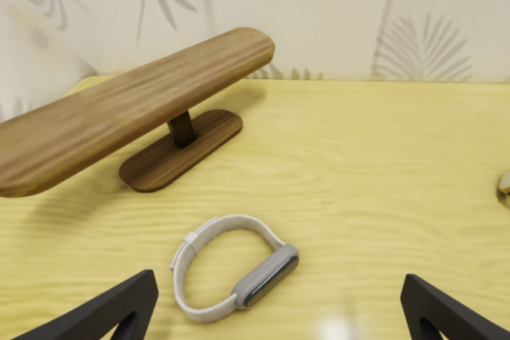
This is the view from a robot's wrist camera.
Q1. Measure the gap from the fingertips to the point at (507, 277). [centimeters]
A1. 16.1 centimetres.

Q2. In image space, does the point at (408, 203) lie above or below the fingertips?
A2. Above.

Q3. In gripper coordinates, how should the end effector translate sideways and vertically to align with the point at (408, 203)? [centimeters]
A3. Right 10.2 centimetres, down 2.2 centimetres.

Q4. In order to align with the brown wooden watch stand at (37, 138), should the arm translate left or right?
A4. Left.

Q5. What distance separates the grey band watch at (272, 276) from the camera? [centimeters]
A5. 15.1 centimetres.

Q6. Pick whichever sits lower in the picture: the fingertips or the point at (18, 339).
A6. The point at (18, 339).

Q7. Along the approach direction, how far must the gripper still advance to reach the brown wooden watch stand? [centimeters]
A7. 7.5 centimetres.

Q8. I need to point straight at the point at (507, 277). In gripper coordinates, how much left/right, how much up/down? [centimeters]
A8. Right 14.6 centimetres, down 4.6 centimetres.

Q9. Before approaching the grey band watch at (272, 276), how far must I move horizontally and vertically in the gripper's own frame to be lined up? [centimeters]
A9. Left 0.5 centimetres, down 3.2 centimetres.

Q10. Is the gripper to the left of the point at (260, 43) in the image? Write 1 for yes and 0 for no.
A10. 0

